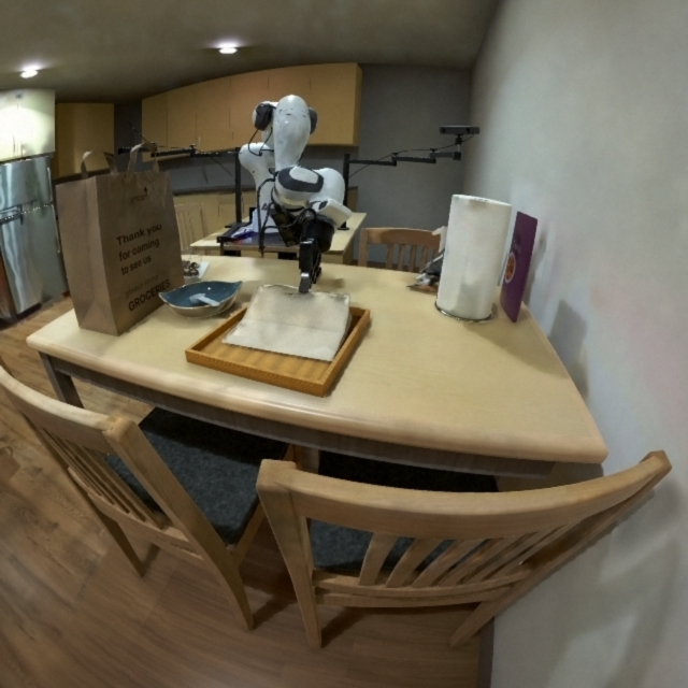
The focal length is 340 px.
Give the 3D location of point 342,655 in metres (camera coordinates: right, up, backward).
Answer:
(-0.005, -0.882, -0.669)

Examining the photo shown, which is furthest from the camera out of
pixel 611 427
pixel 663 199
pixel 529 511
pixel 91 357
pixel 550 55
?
pixel 550 55

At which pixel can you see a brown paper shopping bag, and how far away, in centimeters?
(110, 234), 56.6 centimeters

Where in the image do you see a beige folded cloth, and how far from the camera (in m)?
(306, 332), 0.652 m

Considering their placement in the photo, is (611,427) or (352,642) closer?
(611,427)

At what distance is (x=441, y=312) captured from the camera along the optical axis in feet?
2.656

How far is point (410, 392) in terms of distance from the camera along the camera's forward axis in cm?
53.0

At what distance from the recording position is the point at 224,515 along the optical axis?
0.636 meters

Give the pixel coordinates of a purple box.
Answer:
[525, 223]

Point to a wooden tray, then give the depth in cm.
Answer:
[243,370], 53.7 cm

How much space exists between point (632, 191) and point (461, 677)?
49.80 inches

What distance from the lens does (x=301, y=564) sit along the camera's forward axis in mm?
392

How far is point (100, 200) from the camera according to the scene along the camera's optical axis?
1.673 feet

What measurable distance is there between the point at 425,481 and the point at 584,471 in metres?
0.372

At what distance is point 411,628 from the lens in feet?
2.439

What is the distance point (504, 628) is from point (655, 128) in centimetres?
115.8

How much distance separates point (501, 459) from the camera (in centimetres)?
48.1

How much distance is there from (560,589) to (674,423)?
409mm

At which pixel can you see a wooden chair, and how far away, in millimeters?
(429, 559), 566 millimeters

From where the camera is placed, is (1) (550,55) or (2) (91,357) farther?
(1) (550,55)

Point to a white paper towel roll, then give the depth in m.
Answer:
(471, 258), 0.706 m

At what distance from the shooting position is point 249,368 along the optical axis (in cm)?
53.0

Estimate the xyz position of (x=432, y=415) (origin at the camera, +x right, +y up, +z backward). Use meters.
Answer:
(0.132, -0.106, -0.482)
